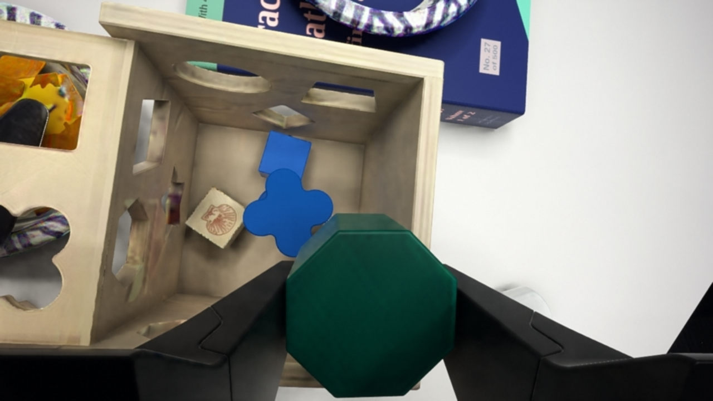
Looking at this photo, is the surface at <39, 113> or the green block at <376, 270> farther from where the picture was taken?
the surface at <39, 113>
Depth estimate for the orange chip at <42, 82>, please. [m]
~0.251 m
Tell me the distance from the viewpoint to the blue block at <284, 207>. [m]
~0.194 m
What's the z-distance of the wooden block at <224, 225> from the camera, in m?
~0.255 m
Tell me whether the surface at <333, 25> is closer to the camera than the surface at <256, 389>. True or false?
false
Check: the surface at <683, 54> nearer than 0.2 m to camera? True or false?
false
